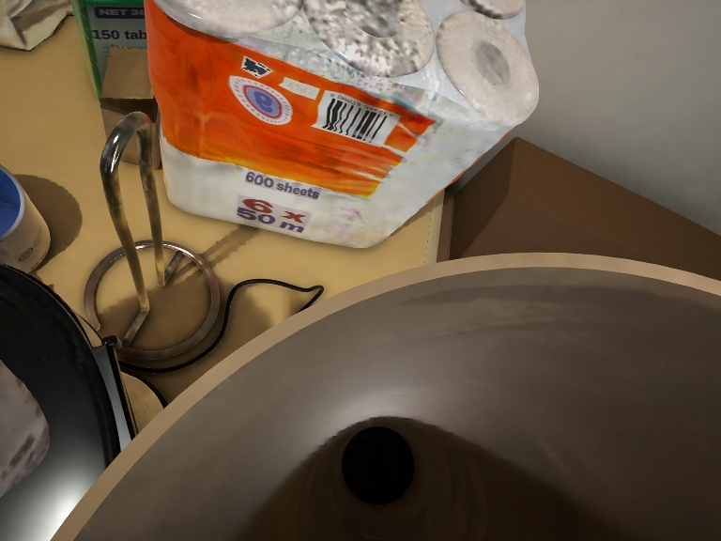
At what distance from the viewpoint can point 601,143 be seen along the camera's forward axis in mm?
738

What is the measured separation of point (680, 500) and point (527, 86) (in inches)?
15.08

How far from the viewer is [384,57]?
306mm

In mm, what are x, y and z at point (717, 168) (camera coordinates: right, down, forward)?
(622, -177, 743)

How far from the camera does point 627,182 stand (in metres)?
0.815

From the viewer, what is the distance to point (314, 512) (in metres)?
0.117

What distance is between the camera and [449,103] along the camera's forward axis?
1.084ft

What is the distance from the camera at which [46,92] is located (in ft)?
1.637

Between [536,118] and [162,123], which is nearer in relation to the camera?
[162,123]

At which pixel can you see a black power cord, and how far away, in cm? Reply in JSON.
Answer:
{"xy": [254, 280], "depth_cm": 47.9}

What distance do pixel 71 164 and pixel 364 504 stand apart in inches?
18.89

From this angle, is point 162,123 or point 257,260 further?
point 257,260

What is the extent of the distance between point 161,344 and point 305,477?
1.381ft

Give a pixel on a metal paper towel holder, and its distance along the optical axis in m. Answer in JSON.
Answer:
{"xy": [108, 156], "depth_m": 0.199}

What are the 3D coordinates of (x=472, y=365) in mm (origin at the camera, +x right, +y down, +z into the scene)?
(13, 11, 48)

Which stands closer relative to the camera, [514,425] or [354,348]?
[354,348]

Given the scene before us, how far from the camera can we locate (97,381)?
0.156 m

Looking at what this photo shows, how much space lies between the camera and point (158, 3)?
0.261 m

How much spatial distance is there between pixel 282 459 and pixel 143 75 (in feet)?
1.485
